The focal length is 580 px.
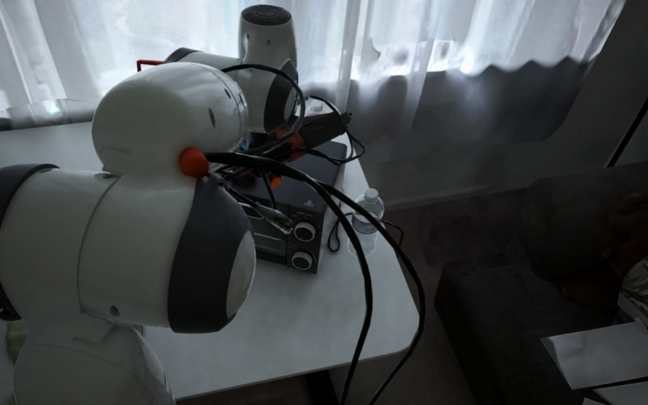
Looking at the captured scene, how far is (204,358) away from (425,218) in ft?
4.605

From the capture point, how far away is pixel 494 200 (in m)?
2.437

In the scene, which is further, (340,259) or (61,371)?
(340,259)

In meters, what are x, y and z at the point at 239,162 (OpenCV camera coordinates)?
(-0.065, -0.031, 0.442)

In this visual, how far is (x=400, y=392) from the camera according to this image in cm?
187.7

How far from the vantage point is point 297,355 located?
1.145 meters

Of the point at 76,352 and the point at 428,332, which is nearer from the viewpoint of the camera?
the point at 76,352

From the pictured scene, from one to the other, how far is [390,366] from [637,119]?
1169mm

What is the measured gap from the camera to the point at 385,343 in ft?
3.849

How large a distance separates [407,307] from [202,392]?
1.486ft

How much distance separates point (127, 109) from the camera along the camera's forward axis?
0.438m

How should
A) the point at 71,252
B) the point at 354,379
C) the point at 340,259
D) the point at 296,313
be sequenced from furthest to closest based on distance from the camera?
the point at 354,379 > the point at 340,259 > the point at 296,313 > the point at 71,252

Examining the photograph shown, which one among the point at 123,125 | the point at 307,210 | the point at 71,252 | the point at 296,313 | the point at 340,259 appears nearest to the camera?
the point at 71,252

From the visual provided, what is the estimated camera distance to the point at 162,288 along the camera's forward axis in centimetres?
39.8

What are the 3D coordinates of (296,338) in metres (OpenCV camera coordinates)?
(-0.056, 0.276, 1.168)

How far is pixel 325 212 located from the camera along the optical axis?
3.702 feet

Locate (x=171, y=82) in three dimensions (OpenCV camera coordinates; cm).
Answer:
(-12.1, -9.6, 46.0)

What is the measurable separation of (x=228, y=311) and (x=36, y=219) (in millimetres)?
149

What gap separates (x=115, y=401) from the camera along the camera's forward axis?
0.408 m

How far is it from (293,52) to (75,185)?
46.5 cm

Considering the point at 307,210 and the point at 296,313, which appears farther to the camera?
the point at 296,313

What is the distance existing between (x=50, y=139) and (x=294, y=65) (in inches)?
36.25

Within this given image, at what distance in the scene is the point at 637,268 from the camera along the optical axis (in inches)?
62.07
